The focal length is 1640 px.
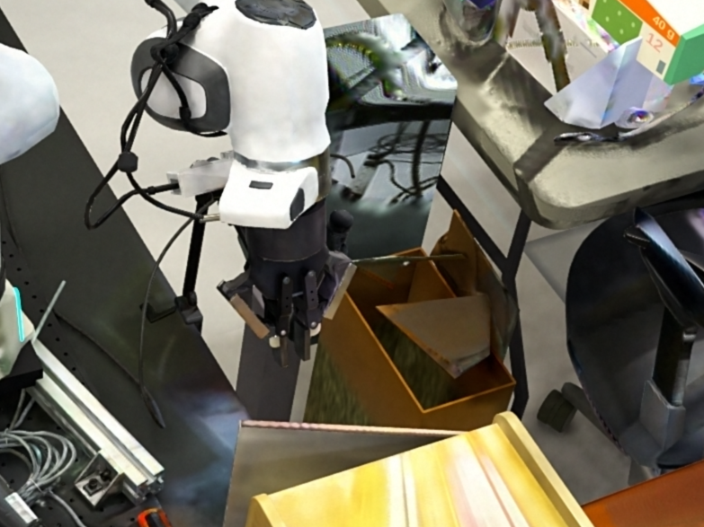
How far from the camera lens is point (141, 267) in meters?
2.102

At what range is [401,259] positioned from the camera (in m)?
2.360

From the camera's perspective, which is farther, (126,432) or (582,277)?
(582,277)

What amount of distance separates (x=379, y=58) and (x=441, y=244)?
293mm

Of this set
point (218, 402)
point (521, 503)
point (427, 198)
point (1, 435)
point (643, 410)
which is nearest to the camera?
point (521, 503)

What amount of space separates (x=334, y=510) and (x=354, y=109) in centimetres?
90.2

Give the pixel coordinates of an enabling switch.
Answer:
[2,507]

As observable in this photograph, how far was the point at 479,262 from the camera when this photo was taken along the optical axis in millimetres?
2351

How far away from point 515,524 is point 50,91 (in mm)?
634

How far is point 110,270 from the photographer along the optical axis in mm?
2091

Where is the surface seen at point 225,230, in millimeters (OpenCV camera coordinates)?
(-245, -64, 3173)

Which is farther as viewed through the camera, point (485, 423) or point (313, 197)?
point (485, 423)

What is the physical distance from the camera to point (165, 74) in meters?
1.408

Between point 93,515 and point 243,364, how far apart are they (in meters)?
0.814

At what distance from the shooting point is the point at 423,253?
8.097ft

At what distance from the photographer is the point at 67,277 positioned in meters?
2.072

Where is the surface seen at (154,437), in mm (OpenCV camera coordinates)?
(-231, 204, 1916)

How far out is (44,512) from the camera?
180.9 centimetres
